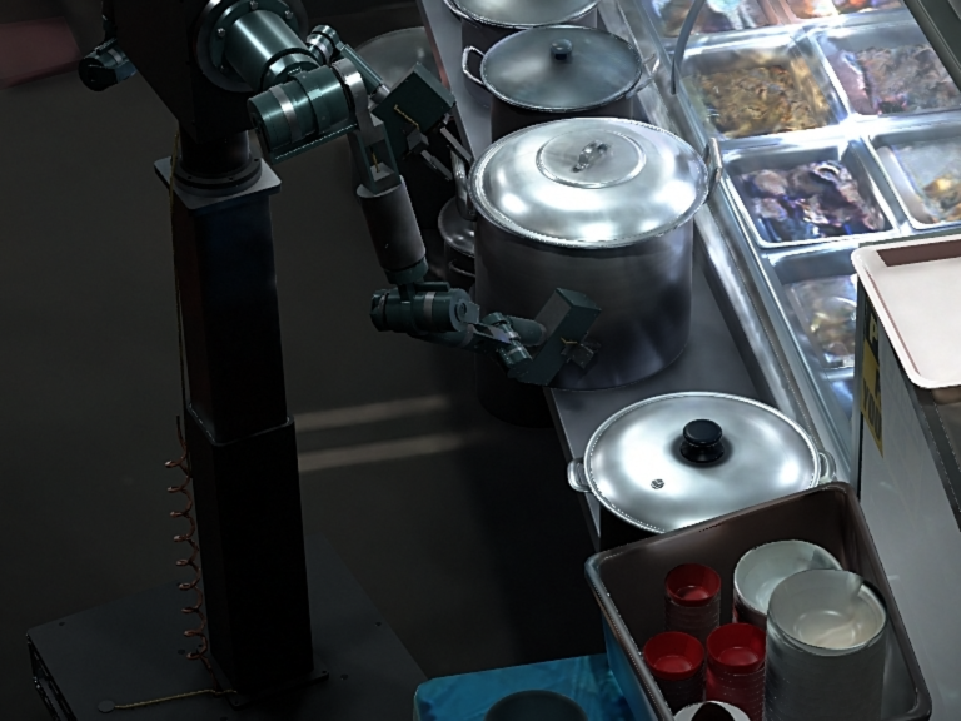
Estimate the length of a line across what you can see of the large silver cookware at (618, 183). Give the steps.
Real size ≈ 37.1 cm
Opposite edges: (472, 183), (706, 183)
Size in the image = 706 - 472 = 234 px
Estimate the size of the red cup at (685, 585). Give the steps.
Real size ≈ 7.5 cm
Opposite edges: (665, 585), (720, 585)
Size in the image = 720 - 665 = 55 px
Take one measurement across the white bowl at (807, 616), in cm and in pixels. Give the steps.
Real size ≈ 15.4 cm
Opposite edges: (769, 612), (889, 612)
Size in the image = 889 - 769 = 120 px
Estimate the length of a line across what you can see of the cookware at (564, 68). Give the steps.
Real size ≈ 28.2 cm
Opposite edges: (480, 68), (641, 68)
Size in the image = 641 - 480 = 161 px
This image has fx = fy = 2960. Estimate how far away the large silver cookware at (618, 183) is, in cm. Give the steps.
Distance = focal length · real size / size in the image = 2960 · 37.1 / 234 = 469.3 cm
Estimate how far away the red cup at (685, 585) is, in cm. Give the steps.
Distance = focal length · real size / size in the image = 2960 · 7.5 / 55 = 403.6 cm
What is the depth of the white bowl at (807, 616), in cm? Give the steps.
Distance = focal length · real size / size in the image = 2960 · 15.4 / 120 = 379.9 cm
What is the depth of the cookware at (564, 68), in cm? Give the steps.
Distance = focal length · real size / size in the image = 2960 · 28.2 / 161 = 518.5 cm
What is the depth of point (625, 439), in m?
4.295
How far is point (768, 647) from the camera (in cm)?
385.8
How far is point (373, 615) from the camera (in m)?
5.098
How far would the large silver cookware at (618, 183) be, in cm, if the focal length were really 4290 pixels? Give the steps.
Distance = focal length · real size / size in the image = 4290 · 37.1 / 234 = 680.2 cm
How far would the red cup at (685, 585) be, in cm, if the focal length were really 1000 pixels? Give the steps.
Distance = focal length · real size / size in the image = 1000 · 7.5 / 55 = 136.4 cm
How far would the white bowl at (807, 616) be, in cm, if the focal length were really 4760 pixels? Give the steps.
Distance = focal length · real size / size in the image = 4760 · 15.4 / 120 = 610.9 cm
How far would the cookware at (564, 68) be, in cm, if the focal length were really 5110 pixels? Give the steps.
Distance = focal length · real size / size in the image = 5110 · 28.2 / 161 = 895.0 cm
